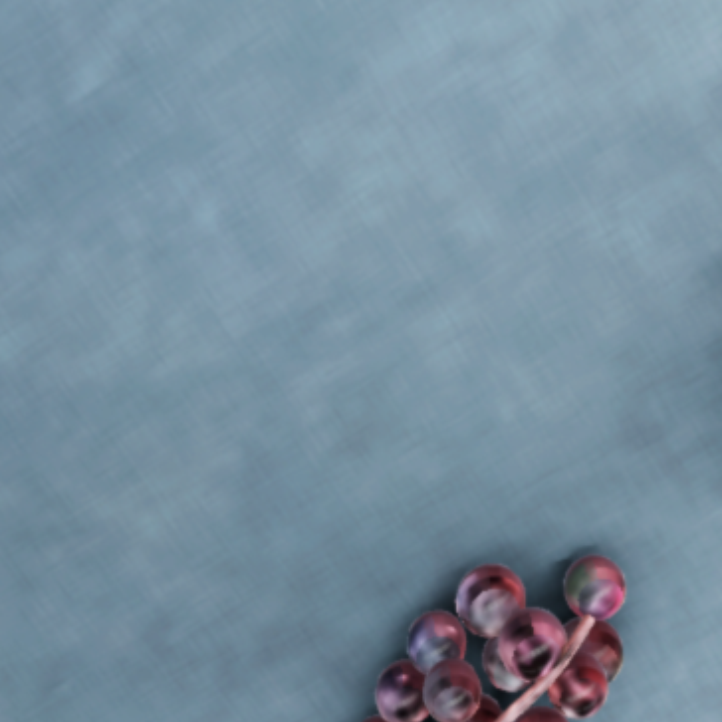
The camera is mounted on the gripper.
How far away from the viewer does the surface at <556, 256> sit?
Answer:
About 30.9 cm.
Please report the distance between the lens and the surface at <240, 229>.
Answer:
About 30.6 cm.
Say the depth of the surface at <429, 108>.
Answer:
About 29.8 cm.
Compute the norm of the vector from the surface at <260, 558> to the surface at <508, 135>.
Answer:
About 13.8 cm.
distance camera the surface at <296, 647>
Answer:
About 33.9 cm.
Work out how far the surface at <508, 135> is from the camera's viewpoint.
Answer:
About 30.0 cm.
